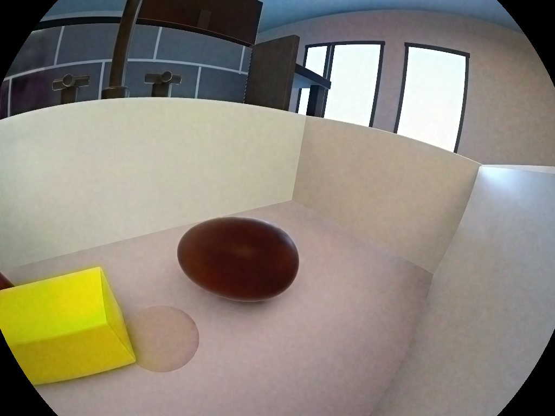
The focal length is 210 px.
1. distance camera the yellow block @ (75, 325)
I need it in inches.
1.3
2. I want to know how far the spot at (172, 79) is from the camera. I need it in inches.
5.6
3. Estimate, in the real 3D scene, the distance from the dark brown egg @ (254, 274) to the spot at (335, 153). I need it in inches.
5.6
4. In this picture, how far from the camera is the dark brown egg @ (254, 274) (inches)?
2.9
